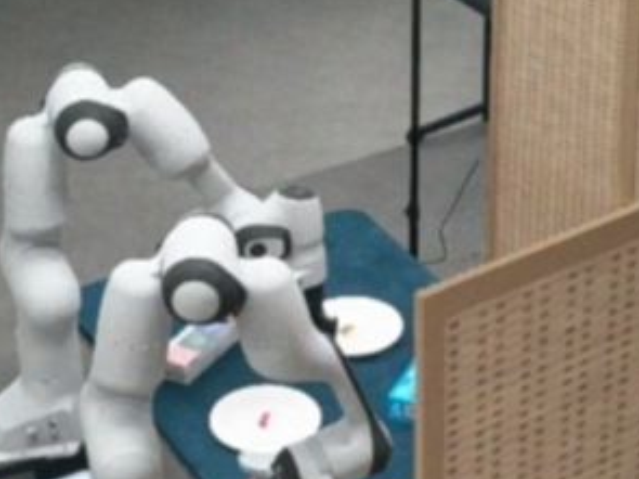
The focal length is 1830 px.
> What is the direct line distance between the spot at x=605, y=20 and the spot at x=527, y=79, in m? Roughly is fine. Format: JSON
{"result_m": 0.4}
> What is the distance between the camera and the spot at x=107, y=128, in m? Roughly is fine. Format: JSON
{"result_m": 3.0}
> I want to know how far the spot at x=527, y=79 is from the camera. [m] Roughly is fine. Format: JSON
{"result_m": 4.2}
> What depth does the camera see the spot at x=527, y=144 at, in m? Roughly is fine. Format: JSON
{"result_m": 4.3}
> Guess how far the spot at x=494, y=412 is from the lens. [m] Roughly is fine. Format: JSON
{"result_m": 1.8}
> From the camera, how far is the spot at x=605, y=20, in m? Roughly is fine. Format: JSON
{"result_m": 3.9}
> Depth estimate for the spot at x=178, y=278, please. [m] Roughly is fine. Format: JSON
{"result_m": 2.6}
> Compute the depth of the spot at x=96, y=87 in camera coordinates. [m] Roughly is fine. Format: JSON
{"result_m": 3.0}
